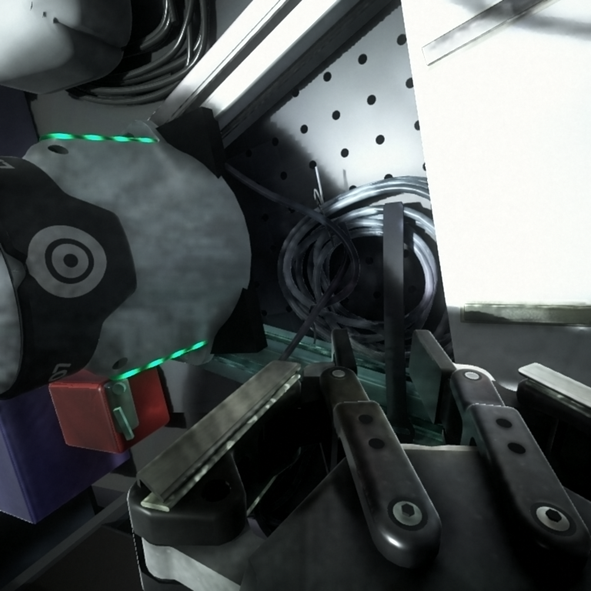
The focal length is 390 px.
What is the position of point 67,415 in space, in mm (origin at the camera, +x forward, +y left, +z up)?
(400, 234, -123)

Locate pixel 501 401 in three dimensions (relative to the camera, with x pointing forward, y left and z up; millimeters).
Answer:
(110, -58, -30)

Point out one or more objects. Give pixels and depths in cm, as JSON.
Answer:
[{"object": "grey cable coil", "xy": [287, 270], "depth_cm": 27.8}, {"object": "dark cable coil", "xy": [130, 78], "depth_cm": 34.2}, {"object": "dark flat strip", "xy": [390, 319], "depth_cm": 24.0}]

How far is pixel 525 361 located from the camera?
0.20 meters

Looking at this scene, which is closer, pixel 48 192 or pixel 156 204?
pixel 48 192

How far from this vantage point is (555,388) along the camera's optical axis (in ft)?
0.36

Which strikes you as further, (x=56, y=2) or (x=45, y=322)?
(x=56, y=2)

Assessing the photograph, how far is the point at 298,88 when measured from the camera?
27.3 cm

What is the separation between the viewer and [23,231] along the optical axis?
158 millimetres

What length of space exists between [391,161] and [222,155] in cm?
11.4

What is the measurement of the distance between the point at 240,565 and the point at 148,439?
454 mm

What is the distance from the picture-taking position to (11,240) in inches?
6.04

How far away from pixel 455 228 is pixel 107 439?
0.36 m

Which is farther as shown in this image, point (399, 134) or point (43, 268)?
point (399, 134)

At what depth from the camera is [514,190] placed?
0.18 metres

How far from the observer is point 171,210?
0.743 ft

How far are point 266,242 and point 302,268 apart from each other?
0.04 m

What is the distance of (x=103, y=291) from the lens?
186mm
